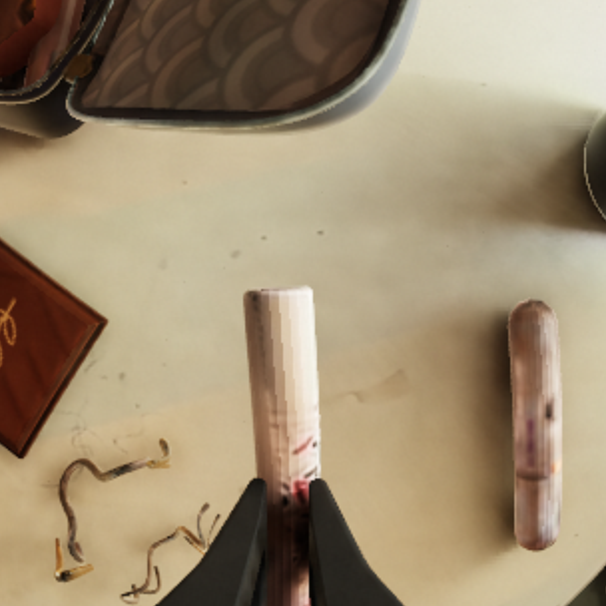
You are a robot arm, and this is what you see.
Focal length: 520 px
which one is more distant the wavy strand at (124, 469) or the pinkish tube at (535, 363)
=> The pinkish tube.
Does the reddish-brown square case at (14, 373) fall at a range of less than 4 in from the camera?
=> No.
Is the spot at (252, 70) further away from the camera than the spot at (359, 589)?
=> Yes.
